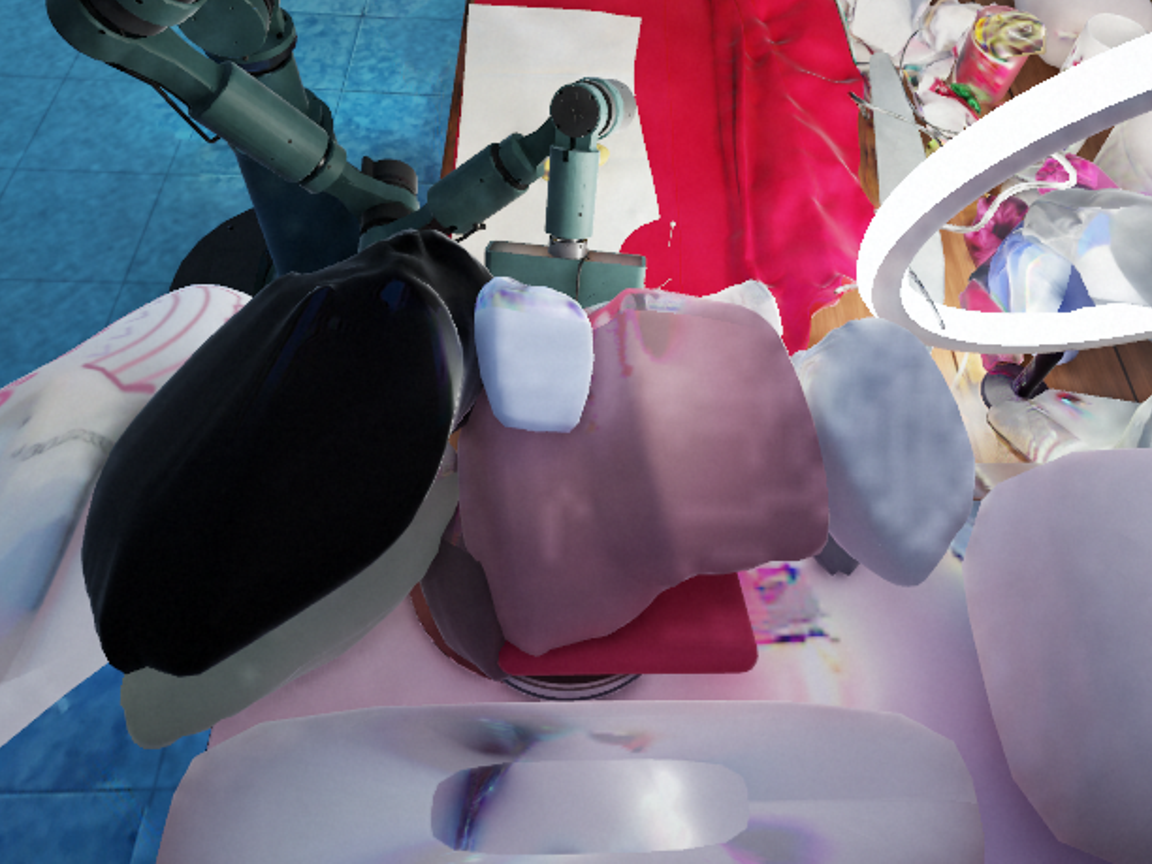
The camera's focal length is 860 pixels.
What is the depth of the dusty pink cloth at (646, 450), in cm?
57.1
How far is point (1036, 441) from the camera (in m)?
0.925
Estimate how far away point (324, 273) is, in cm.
51.9
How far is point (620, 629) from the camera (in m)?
0.576
